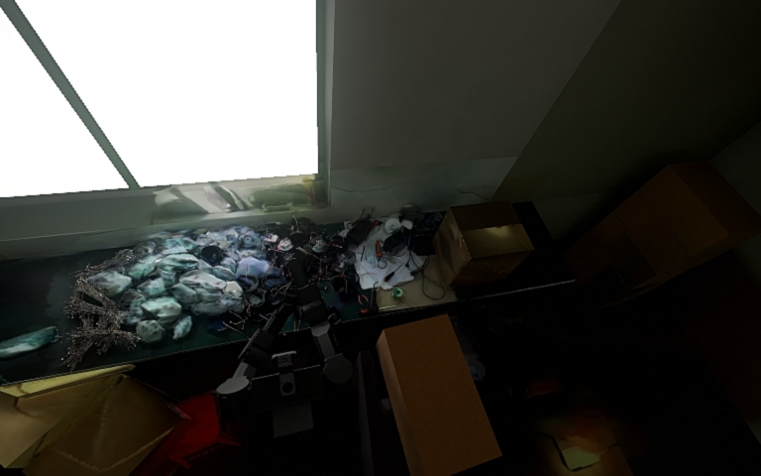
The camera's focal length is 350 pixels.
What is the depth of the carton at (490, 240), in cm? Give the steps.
Physical size ≈ 57.2 cm
Edges: (435, 250), (526, 234)
Size in pixels = √((526 - 435)² + (250 - 234)²) = 92 px
Distance = focal length · physical size / size in pixels = 350 · 57.2 / 92 = 217.6 cm
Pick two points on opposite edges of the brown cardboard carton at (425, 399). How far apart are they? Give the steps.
Physical size ≈ 37.8 cm
Edges: (392, 408), (475, 386)
Size in pixels = √((475 - 392)² + (408 - 386)²) = 86 px
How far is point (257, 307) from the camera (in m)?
1.966
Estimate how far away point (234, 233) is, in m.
2.064
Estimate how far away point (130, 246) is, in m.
2.055
